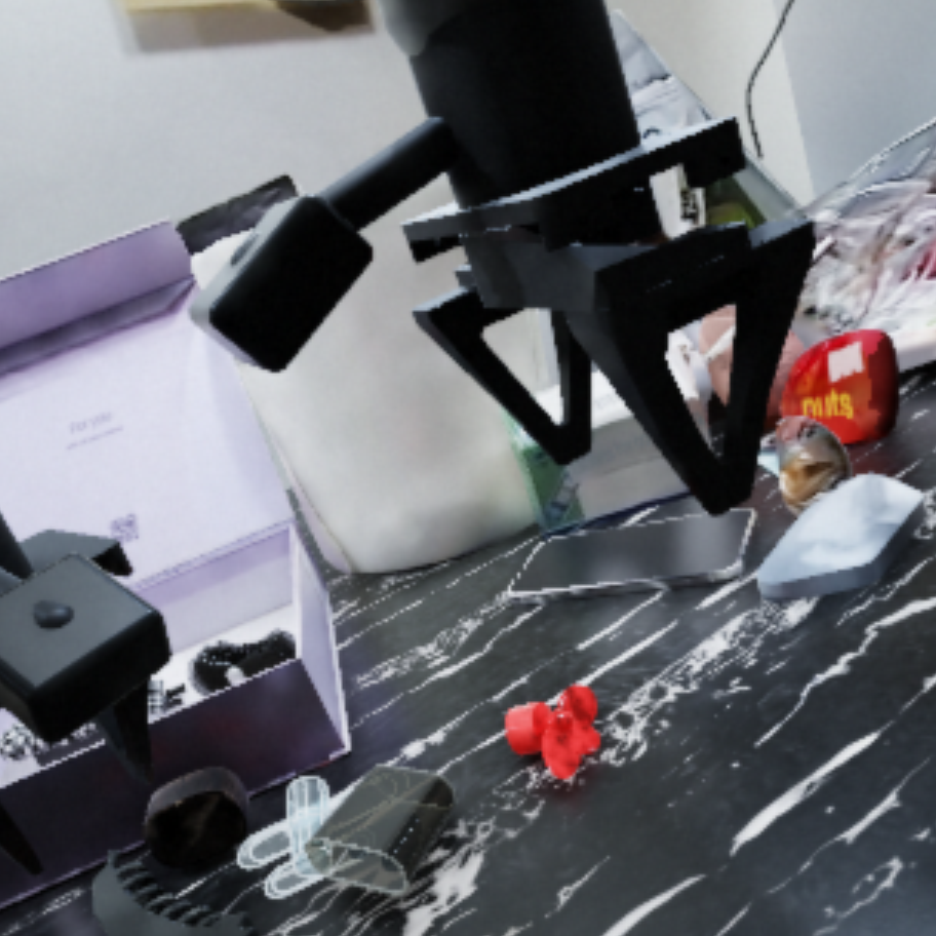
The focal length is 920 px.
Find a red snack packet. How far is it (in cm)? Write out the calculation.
Location: (829, 371)
Endpoints: (785, 389), (899, 389)
Apparent size = 899 − 785 = 114 px
Physical size ≈ 7.6 cm
Depth = focal length × physical size ÷ apparent size = 920 × 7.6 ÷ 114 = 61.3 cm
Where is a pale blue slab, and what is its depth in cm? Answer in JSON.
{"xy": [857, 515], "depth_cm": 47.4}
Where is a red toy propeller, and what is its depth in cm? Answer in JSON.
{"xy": [540, 728], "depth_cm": 39.8}
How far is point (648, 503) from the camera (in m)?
0.61
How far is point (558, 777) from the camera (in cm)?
37.6
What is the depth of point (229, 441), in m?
0.67
